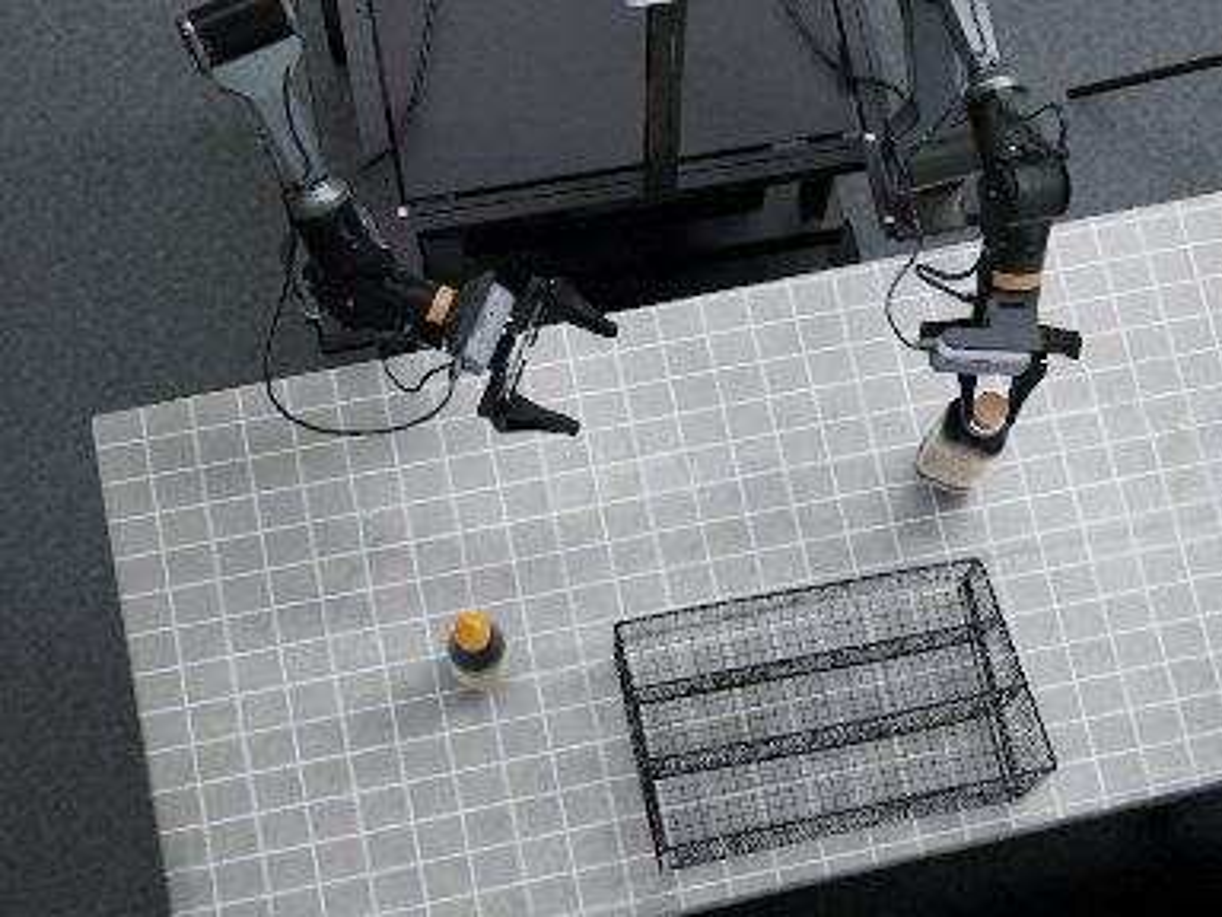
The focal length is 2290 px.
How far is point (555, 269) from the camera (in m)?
2.896
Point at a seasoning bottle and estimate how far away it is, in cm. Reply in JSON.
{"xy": [475, 670], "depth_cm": 214.6}
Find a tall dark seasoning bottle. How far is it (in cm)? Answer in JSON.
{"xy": [949, 456], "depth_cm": 219.1}
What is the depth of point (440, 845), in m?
2.188
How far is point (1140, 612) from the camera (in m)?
2.310
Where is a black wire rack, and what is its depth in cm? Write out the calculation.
Location: (657, 772)
Endpoints: (633, 751), (1021, 670)
Apparent size = sqrt((1021 - 633)^2 + (751 - 670)^2) = 396 px
Actual size: about 37.7 cm
Distance = focal length * actual size / apparent size = 2290 * 37.7 / 396 = 218.0 cm
